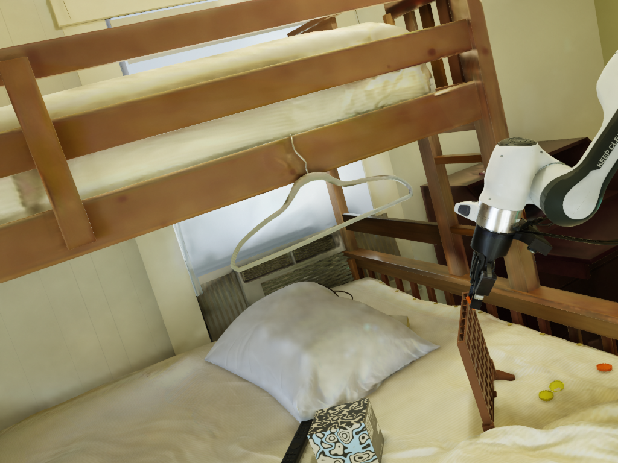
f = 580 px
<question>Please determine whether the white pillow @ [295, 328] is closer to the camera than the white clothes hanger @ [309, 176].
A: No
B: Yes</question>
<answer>A</answer>
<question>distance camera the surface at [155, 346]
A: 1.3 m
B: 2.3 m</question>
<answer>B</answer>
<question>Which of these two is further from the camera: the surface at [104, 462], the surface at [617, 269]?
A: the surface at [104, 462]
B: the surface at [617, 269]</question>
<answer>B</answer>
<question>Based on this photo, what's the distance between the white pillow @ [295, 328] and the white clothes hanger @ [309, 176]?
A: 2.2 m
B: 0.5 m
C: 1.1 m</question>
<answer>B</answer>
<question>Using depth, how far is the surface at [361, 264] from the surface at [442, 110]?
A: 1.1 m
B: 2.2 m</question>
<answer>A</answer>
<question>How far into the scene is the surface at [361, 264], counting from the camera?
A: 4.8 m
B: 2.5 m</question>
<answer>B</answer>
